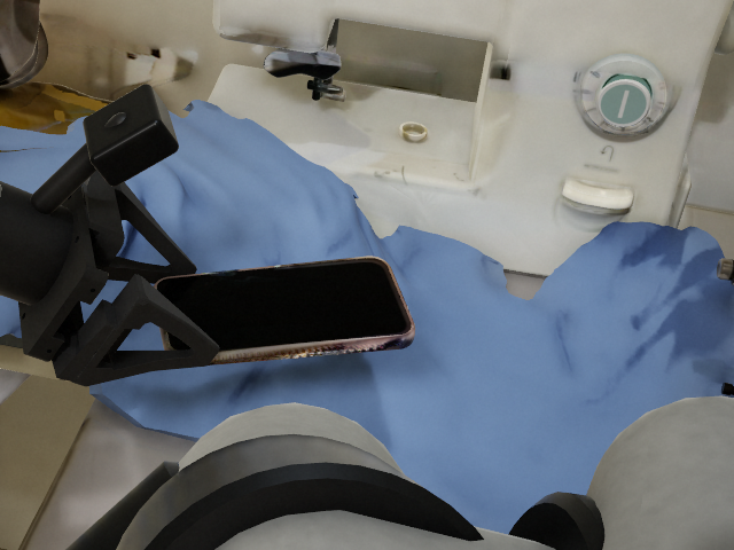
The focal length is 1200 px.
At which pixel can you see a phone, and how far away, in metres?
[351,317], 0.719 metres

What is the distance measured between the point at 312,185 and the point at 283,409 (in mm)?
517

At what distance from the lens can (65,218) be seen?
0.640 metres

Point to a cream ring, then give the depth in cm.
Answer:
(414, 139), 100.9 cm

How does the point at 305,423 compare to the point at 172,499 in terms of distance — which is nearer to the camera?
the point at 172,499

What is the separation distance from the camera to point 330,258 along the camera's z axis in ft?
2.785

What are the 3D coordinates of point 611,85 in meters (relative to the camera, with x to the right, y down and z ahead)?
(0.178, -0.138, 0.876)

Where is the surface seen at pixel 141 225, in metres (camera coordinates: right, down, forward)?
(-0.132, -0.029, 0.706)

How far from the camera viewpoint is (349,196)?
89.1cm

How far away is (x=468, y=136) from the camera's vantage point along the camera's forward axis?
1029 millimetres

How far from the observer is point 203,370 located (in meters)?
0.814

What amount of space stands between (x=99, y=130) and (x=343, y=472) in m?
0.398

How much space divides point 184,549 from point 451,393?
587mm

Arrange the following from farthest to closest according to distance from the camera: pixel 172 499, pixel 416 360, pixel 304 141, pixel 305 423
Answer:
pixel 304 141 > pixel 416 360 > pixel 305 423 > pixel 172 499

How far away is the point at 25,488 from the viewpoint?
60.30 inches

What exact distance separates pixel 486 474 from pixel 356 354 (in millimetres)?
123

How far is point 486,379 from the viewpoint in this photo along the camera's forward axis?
33.62 inches

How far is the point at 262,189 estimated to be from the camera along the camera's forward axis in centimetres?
87.0

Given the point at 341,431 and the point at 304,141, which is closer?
the point at 341,431
